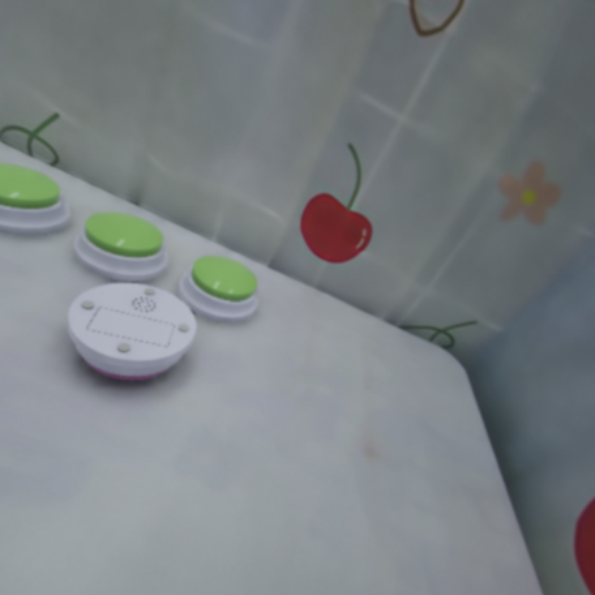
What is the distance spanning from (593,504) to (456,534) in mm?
127

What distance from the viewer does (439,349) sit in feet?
1.698

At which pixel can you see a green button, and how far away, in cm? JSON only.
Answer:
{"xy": [46, 209], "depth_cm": 37.3}

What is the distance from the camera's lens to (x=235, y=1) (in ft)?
1.220

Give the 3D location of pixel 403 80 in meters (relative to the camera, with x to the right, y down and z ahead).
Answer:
(0.115, -0.226, 0.374)

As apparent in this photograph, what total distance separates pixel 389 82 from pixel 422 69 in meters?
0.035

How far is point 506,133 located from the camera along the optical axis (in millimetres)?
375

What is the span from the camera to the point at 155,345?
26.5cm

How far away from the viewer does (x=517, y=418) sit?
40.4cm

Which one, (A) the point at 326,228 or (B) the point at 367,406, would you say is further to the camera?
(A) the point at 326,228

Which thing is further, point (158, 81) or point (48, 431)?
point (158, 81)

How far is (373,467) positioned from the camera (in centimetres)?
29.9

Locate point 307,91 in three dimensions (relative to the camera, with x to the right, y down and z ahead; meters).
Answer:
(0.014, -0.220, 0.394)

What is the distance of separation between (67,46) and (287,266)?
33.9 cm

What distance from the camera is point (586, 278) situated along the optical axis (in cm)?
39.3

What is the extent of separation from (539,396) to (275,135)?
443 mm

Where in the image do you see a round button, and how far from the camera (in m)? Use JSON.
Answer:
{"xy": [124, 334], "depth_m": 0.262}

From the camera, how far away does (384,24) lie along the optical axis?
0.349m

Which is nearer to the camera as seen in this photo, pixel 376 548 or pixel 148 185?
pixel 376 548
